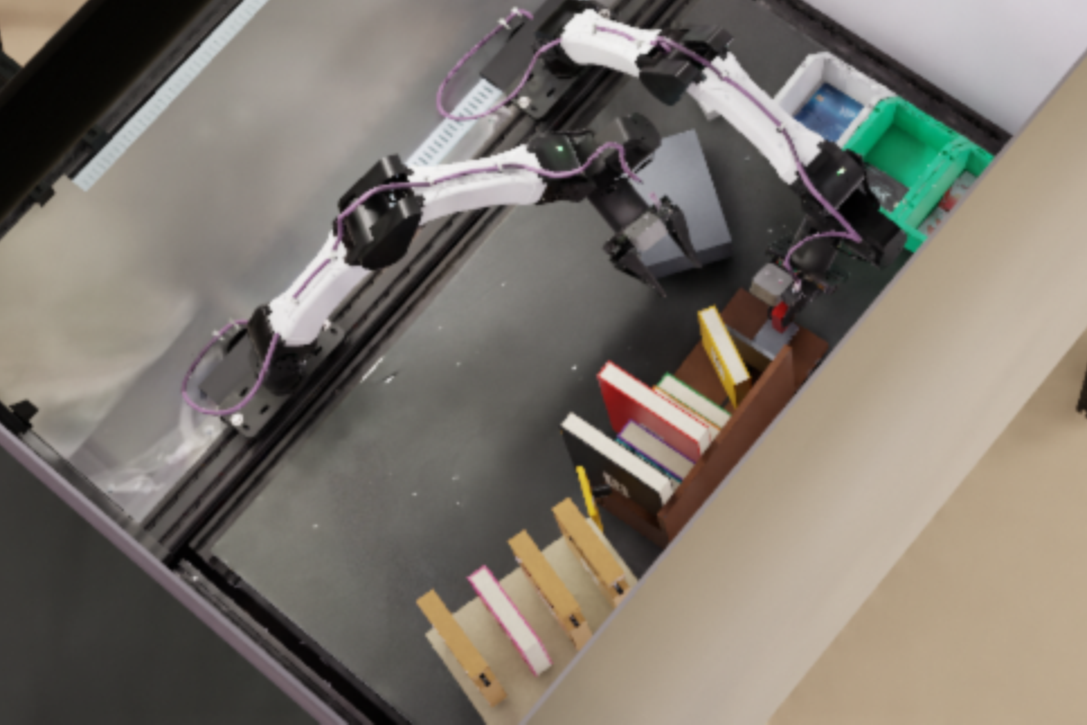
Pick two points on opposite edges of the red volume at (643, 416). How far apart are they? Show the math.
Actual size: about 15.6 cm
Edge pixels: (601, 388), (701, 455)
Size in the image = sqrt((701 - 601)^2 + (455 - 388)^2) = 120 px
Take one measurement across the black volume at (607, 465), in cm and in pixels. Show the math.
Actual size: about 15.9 cm
Edge pixels: (562, 435), (664, 504)
Size in the image = sqrt((664 - 562)^2 + (504 - 435)^2) = 123 px
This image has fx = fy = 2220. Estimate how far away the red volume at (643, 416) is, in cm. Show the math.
Distance from the camera = focal length * actual size / size in the image = 2220 * 15.6 / 120 = 288.6 cm
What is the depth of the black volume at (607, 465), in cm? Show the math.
Distance from the camera = focal length * actual size / size in the image = 2220 * 15.9 / 123 = 287.0 cm
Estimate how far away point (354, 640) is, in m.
2.929
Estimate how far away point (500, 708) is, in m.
2.630
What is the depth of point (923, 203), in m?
2.987
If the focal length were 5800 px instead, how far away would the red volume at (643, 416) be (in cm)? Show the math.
Distance from the camera = focal length * actual size / size in the image = 5800 * 15.6 / 120 = 754.0 cm
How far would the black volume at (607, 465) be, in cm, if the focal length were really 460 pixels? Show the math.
Distance from the camera = focal length * actual size / size in the image = 460 * 15.9 / 123 = 59.5 cm
